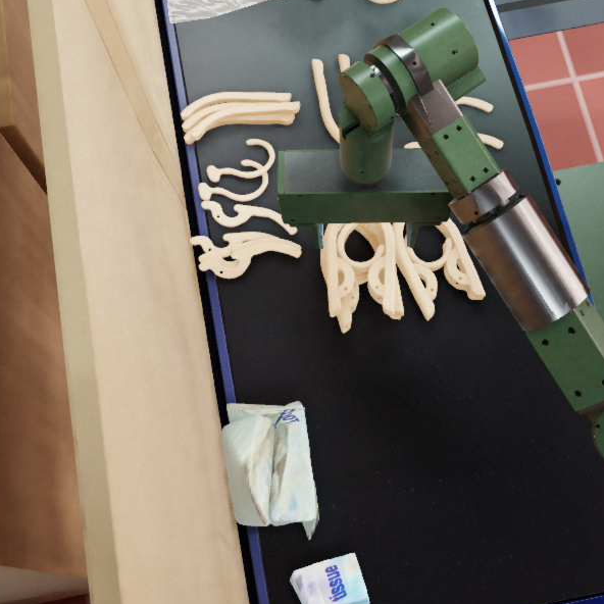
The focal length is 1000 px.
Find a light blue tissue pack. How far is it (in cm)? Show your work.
Position in the image: (254, 468)
Edges: (260, 405), (277, 525)
Span in pixels = √((277 − 260)² + (525 − 405)²) = 121 px
Physical span ≈ 12.0 cm
Depth = focal length × physical span ÷ span in pixels = 1000 × 12.0 ÷ 121 = 99.2 cm
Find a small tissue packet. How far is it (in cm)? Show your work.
Position in the image: (325, 582)
Edges: (300, 600), (364, 581)
Span in pixels = √((364 − 300)² + (600 − 581)²) = 67 px
Physical span ≈ 6.4 cm
Depth = focal length × physical span ÷ span in pixels = 1000 × 6.4 ÷ 67 = 95.5 cm
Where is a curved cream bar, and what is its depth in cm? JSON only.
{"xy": [196, 132], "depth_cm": 114.0}
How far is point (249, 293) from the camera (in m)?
1.094
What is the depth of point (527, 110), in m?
1.166
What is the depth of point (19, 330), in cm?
131.6
